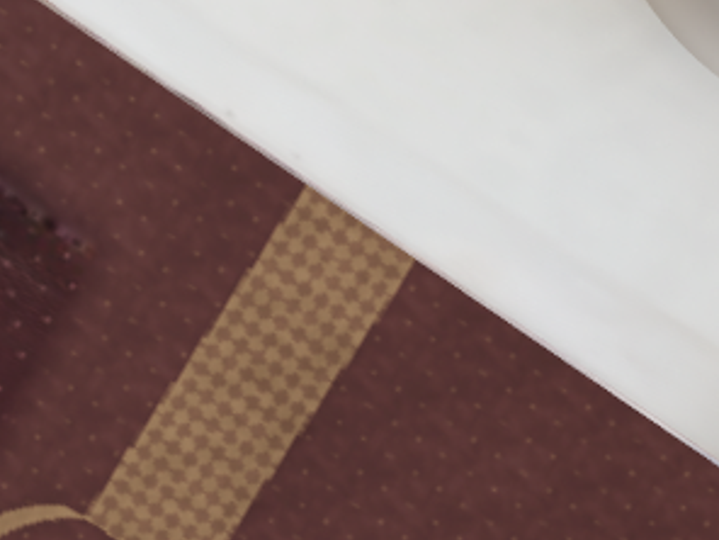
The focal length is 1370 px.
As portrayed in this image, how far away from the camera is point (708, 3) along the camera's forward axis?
1.006ft

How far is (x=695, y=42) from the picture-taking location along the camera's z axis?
1.131ft

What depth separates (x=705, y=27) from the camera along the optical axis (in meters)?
0.325

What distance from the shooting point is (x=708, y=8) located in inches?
12.18

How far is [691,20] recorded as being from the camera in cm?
33.1
